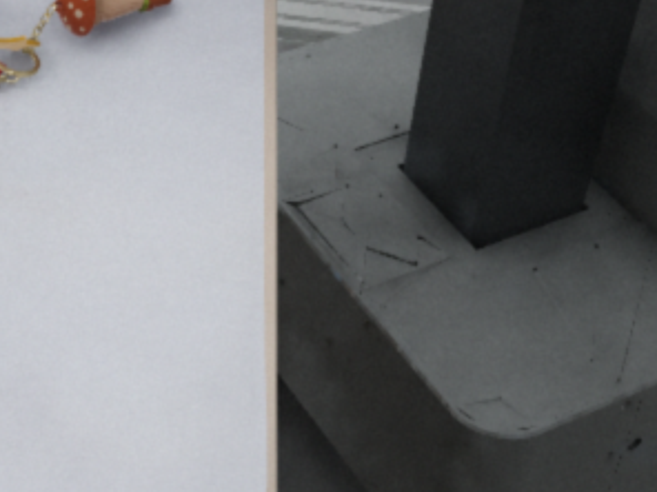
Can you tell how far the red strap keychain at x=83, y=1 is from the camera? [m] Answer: Its depth is about 0.87 metres.
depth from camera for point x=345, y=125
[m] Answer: It's roughly 1.46 metres from the lens.
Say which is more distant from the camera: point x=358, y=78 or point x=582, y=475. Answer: It's point x=358, y=78.
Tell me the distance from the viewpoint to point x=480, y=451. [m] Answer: Estimated at 1.22 metres.
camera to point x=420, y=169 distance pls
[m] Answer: Estimated at 1.39 metres.
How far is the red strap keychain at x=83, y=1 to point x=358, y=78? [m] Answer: Estimated: 0.66 metres.
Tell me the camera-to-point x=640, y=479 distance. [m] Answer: The depth is 1.36 metres.
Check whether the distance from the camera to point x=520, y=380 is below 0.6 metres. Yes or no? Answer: No.
